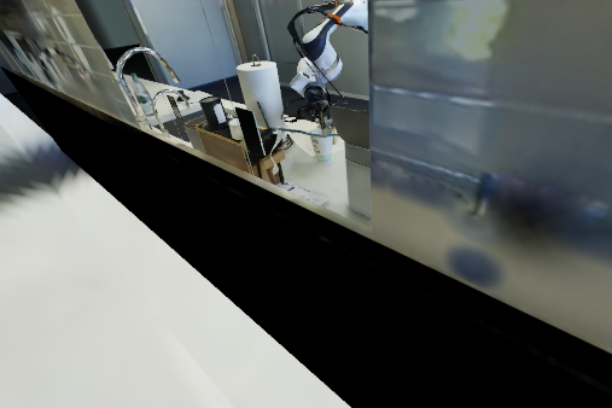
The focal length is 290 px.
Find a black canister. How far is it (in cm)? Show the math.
Position in the image: (217, 112)
Endpoints: (214, 95), (217, 130)
Span in the image = sqrt((217 - 214)**2 + (130 - 95)**2) = 35 px
Real span ~ 11.2 cm
Distance from the camera = focal length * real span / span in the image = 290 * 11.2 / 35 = 92.8 cm
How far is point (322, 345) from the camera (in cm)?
101.3
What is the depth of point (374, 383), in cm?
88.0
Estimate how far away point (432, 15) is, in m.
0.331
